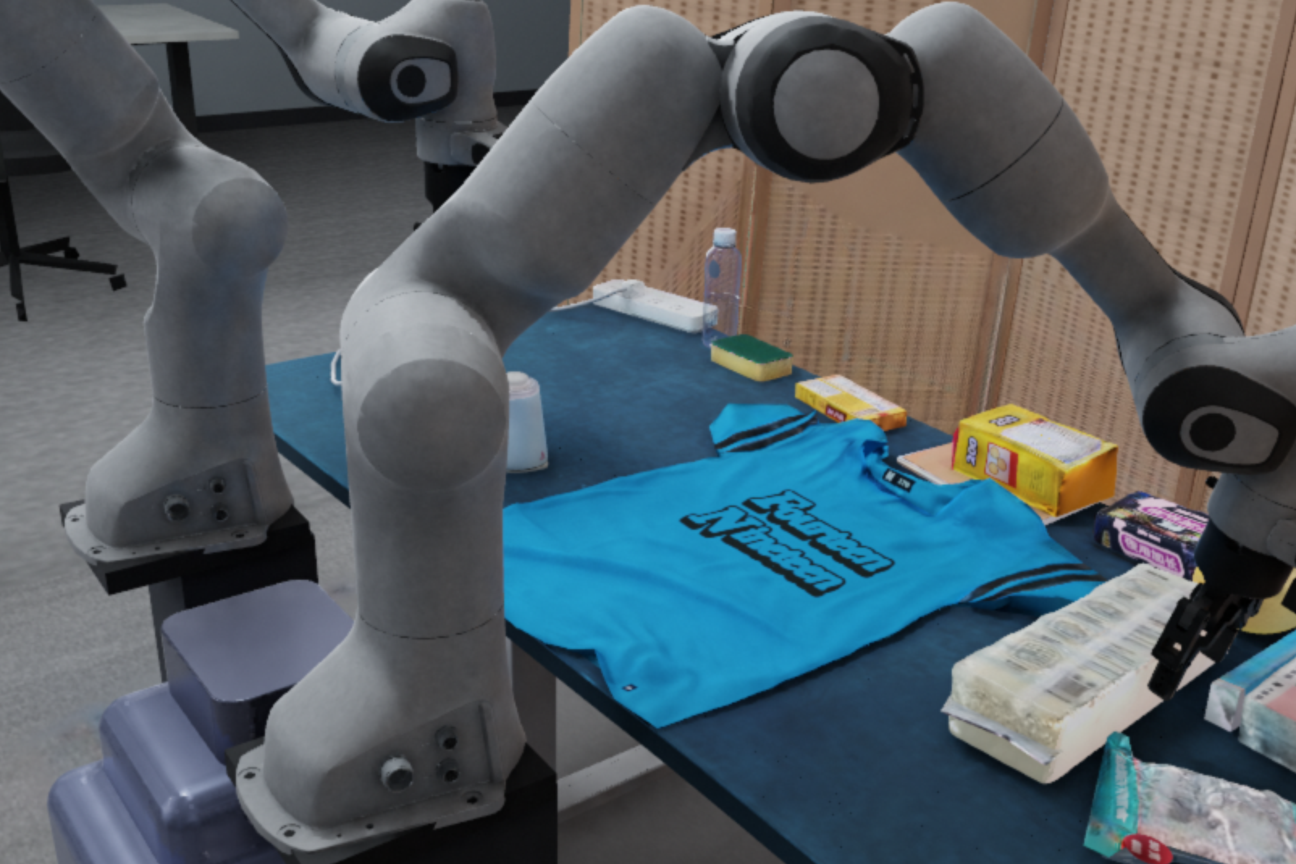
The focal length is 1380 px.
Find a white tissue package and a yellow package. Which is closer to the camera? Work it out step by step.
White tissue package: pixel (1043, 719), depth ≈ 111.8 cm
Yellow package: pixel (1009, 446), depth ≈ 159.8 cm
Depths: 111.8 < 159.8
Closer to the camera: white tissue package
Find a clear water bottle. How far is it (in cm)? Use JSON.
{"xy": [724, 299], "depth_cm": 199.5}
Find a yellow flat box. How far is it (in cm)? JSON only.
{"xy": [860, 402], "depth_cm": 181.8}
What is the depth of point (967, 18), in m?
0.920
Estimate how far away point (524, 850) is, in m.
1.115
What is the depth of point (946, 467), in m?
1.678
